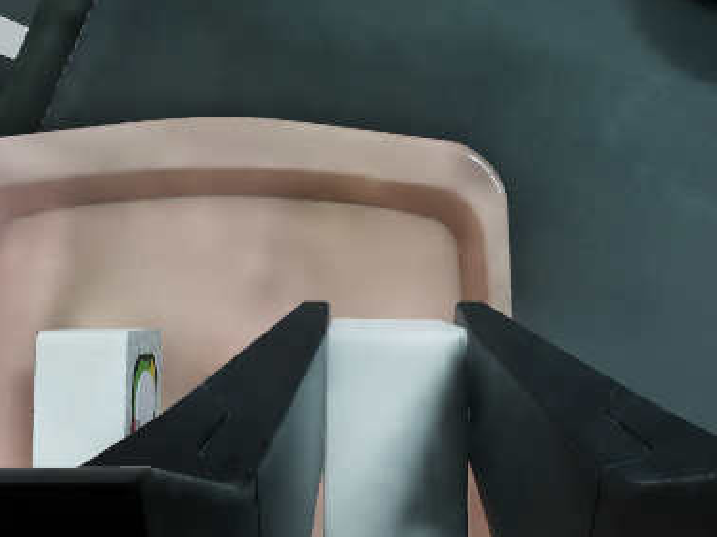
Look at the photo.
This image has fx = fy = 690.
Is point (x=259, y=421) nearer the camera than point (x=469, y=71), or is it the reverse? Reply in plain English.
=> Point (x=259, y=421) is closer.
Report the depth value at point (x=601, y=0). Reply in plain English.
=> It's 20.0 centimetres away.
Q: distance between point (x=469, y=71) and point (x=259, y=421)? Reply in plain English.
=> I get 15.5 centimetres.
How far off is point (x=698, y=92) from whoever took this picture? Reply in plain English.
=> It's 19.9 centimetres away.
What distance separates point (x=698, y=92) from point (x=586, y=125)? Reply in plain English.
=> approx 3.5 centimetres
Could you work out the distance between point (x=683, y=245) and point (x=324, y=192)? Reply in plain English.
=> About 10.3 centimetres apart.
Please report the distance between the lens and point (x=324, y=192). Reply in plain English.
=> Approximately 18.7 centimetres.
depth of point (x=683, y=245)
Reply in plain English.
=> 19.6 centimetres from the camera.
